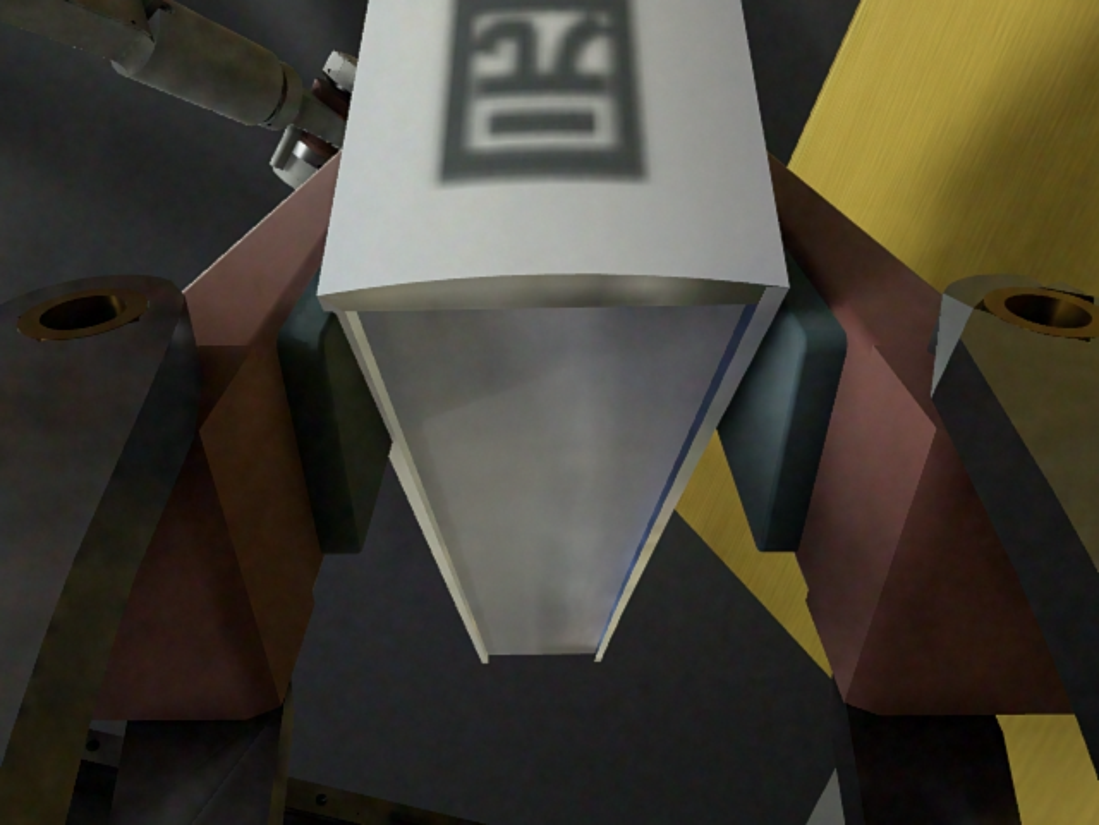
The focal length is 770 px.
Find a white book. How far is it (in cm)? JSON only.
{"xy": [526, 286], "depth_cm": 5.0}
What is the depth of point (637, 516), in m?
0.10
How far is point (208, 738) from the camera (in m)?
0.05
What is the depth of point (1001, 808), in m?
0.04
